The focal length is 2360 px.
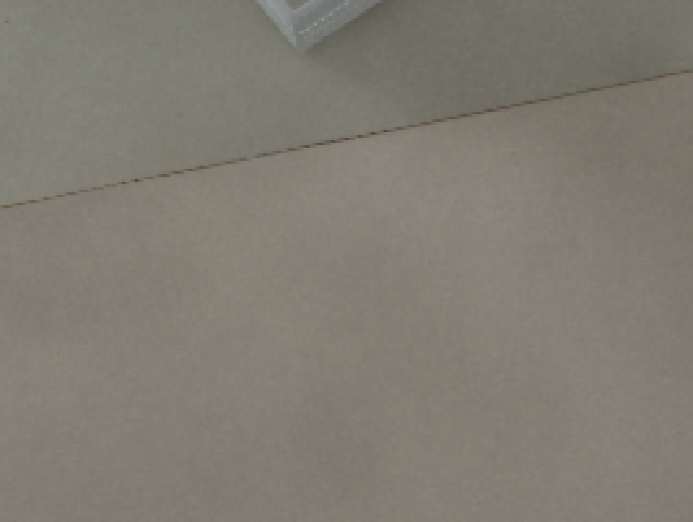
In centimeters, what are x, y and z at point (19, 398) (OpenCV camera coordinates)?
(-14.5, 6.1, 105.4)

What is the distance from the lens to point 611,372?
3.448 ft

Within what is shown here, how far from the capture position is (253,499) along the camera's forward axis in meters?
1.032

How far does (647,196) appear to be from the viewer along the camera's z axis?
1.085m

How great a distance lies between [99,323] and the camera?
3.503 feet

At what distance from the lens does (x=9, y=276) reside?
3.538ft

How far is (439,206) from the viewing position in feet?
3.565

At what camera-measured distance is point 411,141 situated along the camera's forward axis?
110.1cm

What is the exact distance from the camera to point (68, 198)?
43.05 inches

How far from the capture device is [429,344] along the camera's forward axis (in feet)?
3.475

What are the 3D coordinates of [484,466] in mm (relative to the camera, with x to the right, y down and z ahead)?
(60, 89, 1035)
